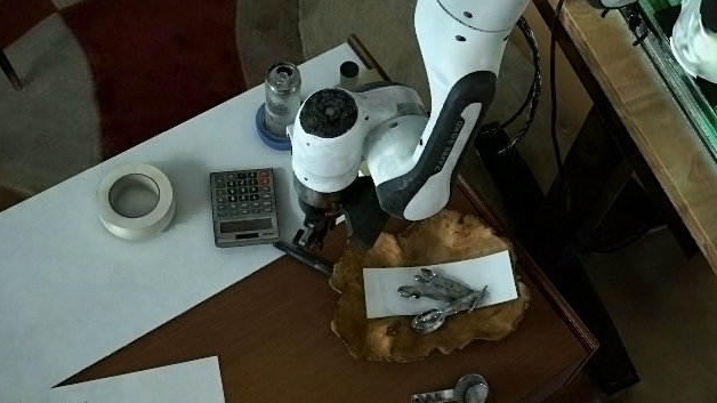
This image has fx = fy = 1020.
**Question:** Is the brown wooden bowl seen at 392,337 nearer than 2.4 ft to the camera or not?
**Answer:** nope

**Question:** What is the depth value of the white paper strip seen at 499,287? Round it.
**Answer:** 5 ft

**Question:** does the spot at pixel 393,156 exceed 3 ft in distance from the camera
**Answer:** yep

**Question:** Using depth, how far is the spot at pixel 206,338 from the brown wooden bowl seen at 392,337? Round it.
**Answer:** 1 ft

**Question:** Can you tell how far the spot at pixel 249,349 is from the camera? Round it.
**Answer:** 5 ft

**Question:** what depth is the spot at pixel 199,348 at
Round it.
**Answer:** 5 ft

